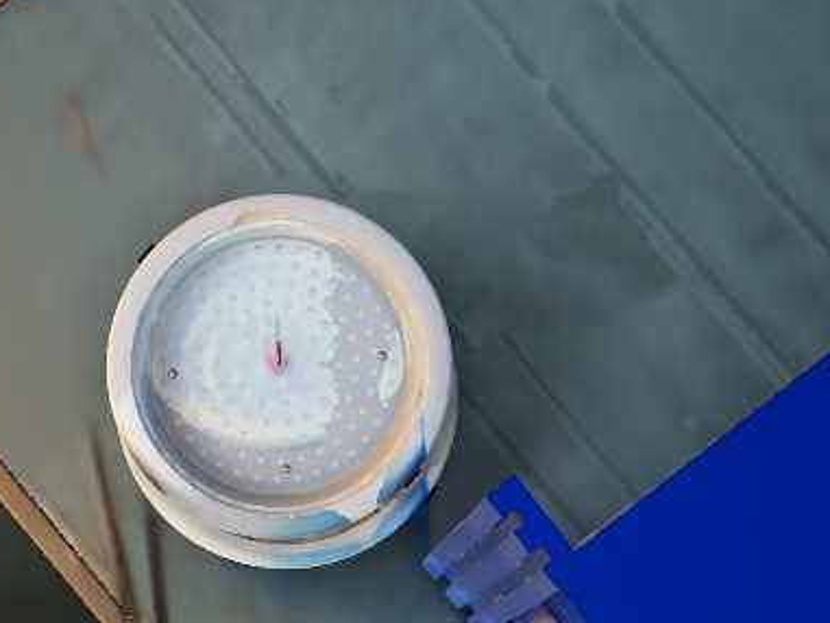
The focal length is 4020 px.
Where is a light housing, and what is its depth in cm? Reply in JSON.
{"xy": [295, 410], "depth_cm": 209.4}
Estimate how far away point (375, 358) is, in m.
2.09
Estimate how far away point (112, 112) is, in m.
2.15
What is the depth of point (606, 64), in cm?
214.8
